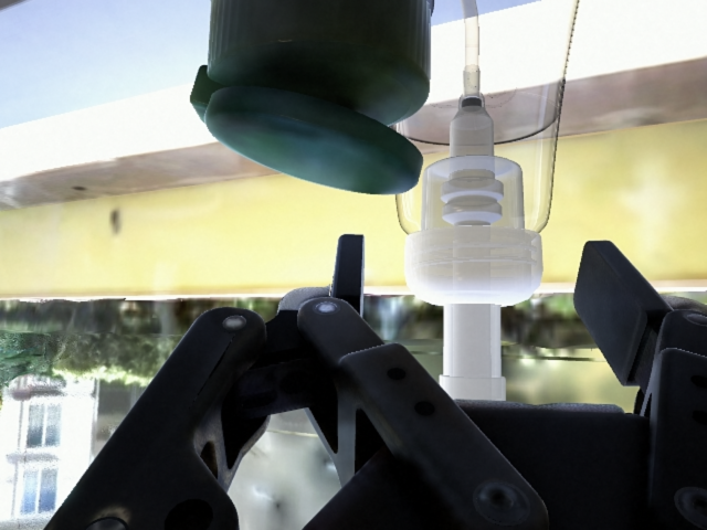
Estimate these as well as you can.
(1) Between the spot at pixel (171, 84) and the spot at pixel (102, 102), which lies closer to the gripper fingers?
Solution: The spot at pixel (171, 84)
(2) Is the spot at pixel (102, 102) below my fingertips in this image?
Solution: No
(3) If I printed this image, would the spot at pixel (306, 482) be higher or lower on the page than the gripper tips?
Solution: Lower
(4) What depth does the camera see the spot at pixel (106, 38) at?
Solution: 29.3 cm
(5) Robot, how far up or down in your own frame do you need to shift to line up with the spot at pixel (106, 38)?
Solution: Up 4.4 cm
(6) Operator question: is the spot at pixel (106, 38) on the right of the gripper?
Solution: No
